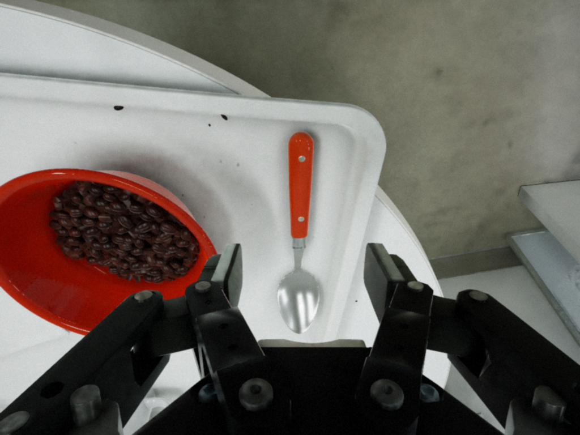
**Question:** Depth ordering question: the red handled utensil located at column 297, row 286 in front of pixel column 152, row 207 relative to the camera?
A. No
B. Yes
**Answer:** A

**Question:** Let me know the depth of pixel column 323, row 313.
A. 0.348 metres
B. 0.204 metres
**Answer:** A

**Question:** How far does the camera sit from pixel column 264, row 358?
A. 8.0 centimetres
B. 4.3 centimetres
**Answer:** A

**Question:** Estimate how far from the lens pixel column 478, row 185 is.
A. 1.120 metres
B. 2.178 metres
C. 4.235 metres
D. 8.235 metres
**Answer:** A

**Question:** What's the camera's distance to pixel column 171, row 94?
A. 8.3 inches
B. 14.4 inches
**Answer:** A

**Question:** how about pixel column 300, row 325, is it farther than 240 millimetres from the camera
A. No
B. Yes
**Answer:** B

